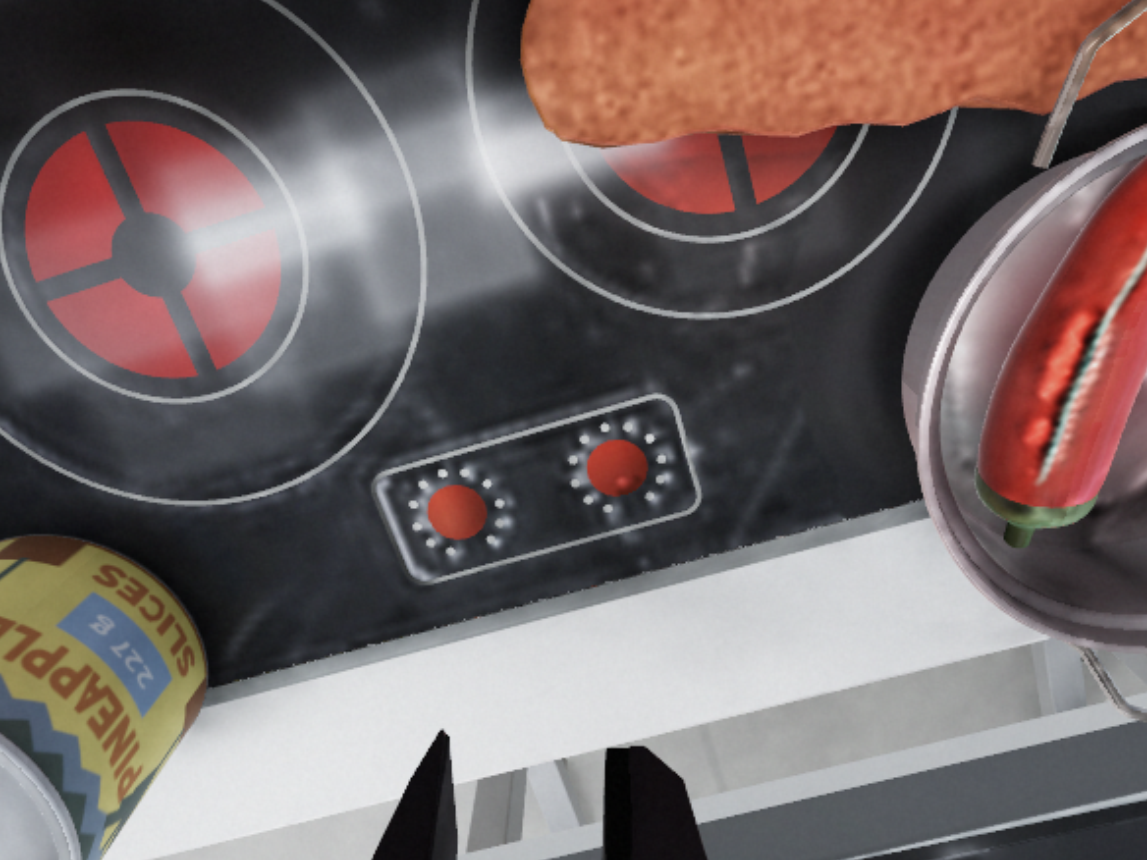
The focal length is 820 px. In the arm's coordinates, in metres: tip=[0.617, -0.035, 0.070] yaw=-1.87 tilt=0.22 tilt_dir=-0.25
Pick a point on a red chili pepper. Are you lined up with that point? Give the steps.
Red chili pepper: pixel (1085, 409)
Where the gripper would land: (551, 566)
Error right in the picture ≈ 0.091 m
Error up in the picture ≈ 0.047 m
Picture right, in the arm's axes = (cos(yaw), sin(yaw)) = (cos(-1.87), sin(-1.87)) = (-0.295, -0.956)
Picture up, in the arm's axes = (-sin(yaw), cos(yaw)) = (0.956, -0.295)
Move = error right * picture right + error up * picture up = 0.091 * (-0.295, -0.956) + 0.047 * (0.956, -0.295) = (0.018, -0.101) m
New position = tip + move = (0.617, -0.035) + (0.018, -0.101) = (0.635, -0.136) m
Distance to move = sqrt(0.018^2 + (-0.101)^2) = 0.103 m
Lined up (within 0.02 m)? 0.103 >= 0.02, so no
